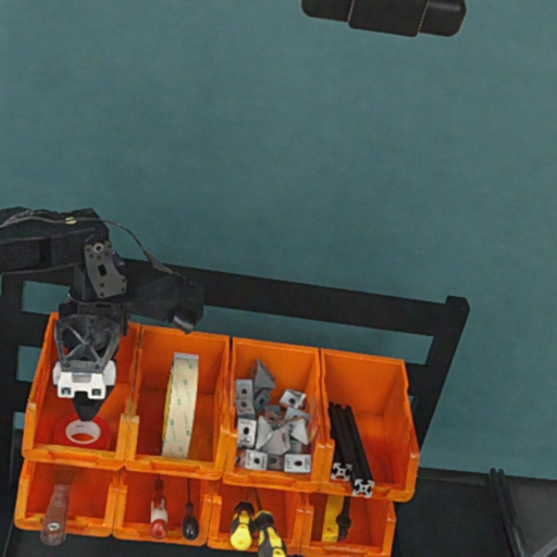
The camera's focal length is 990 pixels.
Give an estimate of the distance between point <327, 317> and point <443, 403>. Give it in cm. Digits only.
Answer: 38
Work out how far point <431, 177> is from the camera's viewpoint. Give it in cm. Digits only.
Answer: 126
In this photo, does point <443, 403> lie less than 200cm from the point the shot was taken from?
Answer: yes
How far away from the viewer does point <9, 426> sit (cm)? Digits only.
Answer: 122
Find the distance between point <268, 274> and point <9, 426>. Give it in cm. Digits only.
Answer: 38
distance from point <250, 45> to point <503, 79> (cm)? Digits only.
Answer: 31
